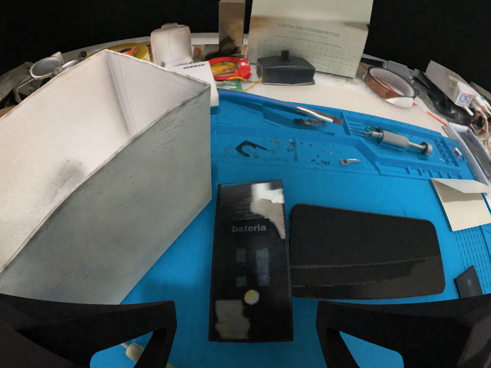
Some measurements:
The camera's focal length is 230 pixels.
In the wrist image, what vertical offset does the surface at x=229, y=94 have from the end effector's pointing axis in mm? up: 151
State whether the white charging hub at pixel x=437, y=72 appears left or right of the gripper. right
What's the planar correction from the current tool axis to the silver precision screwdriver at pixel x=422, y=149 in mm? right: 196 / up: 101
